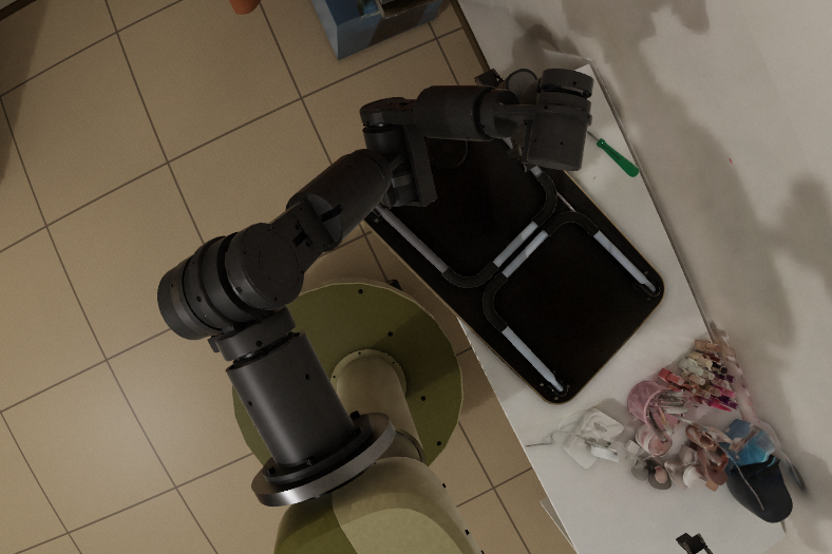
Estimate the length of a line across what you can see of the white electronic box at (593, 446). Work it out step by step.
Physical size ≈ 11.1 cm
Endpoints: (581, 465), (613, 419)
Size in the image = sqrt((613 - 581)^2 + (465 - 419)^2) = 56 px
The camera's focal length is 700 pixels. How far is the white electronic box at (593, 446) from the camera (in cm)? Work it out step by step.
Distance = focal length * physical size / size in the image = 700 * 11.1 / 56 = 138.8 cm
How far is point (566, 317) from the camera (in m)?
1.332
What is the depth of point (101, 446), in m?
1.849
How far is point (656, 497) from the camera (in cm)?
136.7
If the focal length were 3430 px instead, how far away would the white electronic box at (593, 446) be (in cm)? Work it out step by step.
Distance = focal length * physical size / size in the image = 3430 * 11.1 / 56 = 679.9 cm
